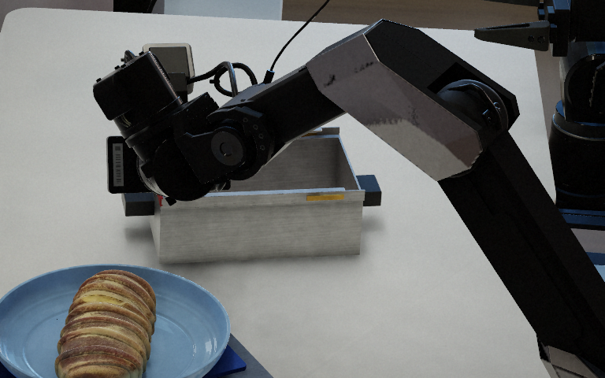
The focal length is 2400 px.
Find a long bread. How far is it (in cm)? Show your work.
Position in the image: (124, 299)
Edges: (65, 319), (151, 335)
Span in the image = sqrt((151 - 65)^2 + (335 - 319)^2) = 87 px
Actual span: about 7.0 cm
Distance from the camera = focal length * actual span / span in the image = 2400 * 7.0 / 87 = 193.1 cm
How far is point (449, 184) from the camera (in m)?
1.87
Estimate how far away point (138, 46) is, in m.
2.65
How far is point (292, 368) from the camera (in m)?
2.08
